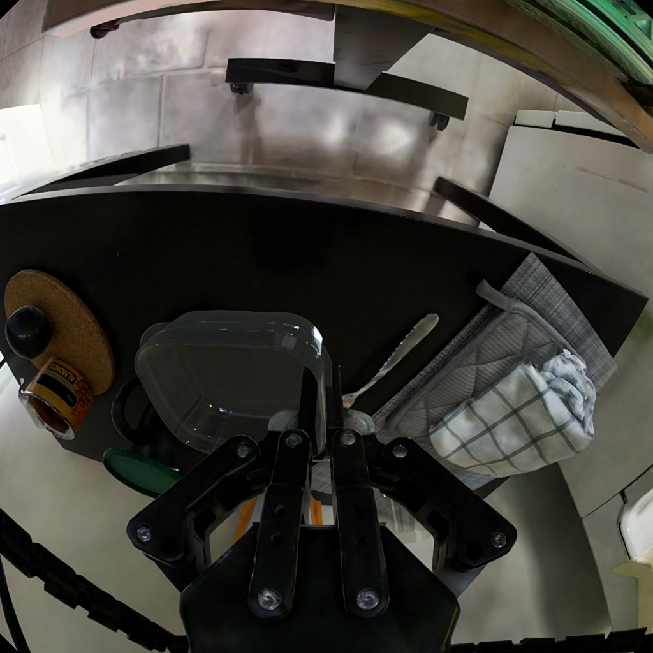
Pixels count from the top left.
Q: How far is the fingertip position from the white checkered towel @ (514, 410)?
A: ~23.0 cm
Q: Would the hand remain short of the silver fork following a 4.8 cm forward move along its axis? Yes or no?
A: yes
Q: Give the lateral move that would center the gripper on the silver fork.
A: 8.4 cm to the right
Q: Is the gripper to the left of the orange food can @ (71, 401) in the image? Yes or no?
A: no
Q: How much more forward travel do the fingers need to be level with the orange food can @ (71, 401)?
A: ~5.9 cm
